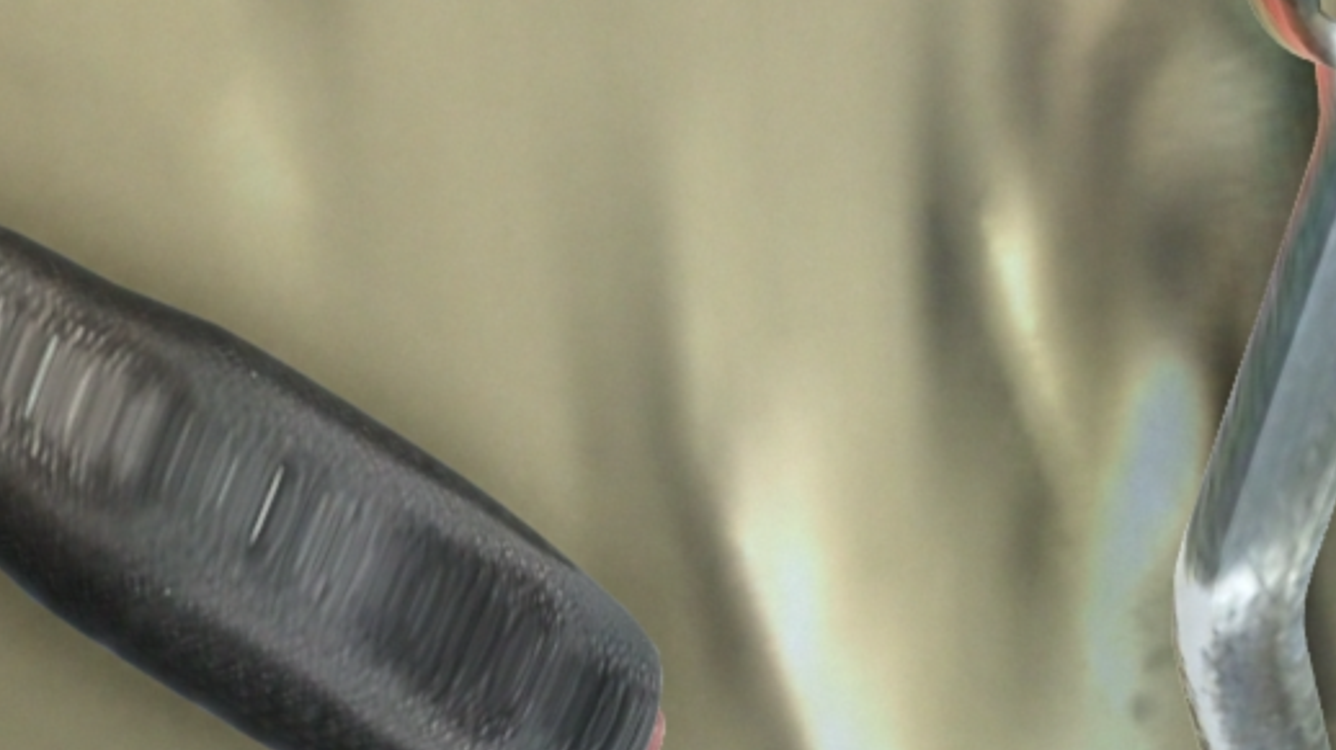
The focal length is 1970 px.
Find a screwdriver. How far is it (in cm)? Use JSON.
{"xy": [60, 369], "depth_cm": 16.6}
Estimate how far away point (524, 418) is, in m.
0.196
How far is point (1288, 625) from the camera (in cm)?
18.4
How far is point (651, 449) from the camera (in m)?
0.198
